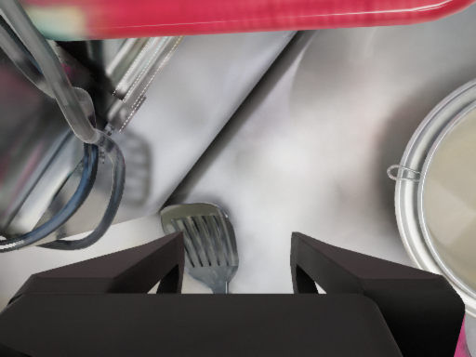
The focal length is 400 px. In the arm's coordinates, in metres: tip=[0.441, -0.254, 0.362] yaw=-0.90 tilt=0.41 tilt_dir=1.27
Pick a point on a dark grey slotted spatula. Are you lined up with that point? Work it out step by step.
Dark grey slotted spatula: at (205, 277)
Going straight down, the gripper lands at: (301, 192)
Error right in the picture ≈ -0.115 m
Error up in the picture ≈ -0.106 m
Picture right, in the arm's axes = (cos(yaw), sin(yaw)) = (cos(-0.90), sin(-0.90)) = (0.622, -0.783)
Picture up, in the arm's axes = (-sin(yaw), cos(yaw)) = (0.783, 0.622)
Move = error right × picture right + error up × picture up = -0.115 × (0.622, -0.783) + (-0.106) × (0.783, 0.622) = (-0.155, 0.024) m
New position = tip + move = (0.441, -0.254) + (-0.155, 0.024) = (0.286, -0.230) m
Distance to move = √((-0.155)² + 0.024²) = 0.157 m
Lined up (within 0.02 m)? 0.157 ≥ 0.02, so no
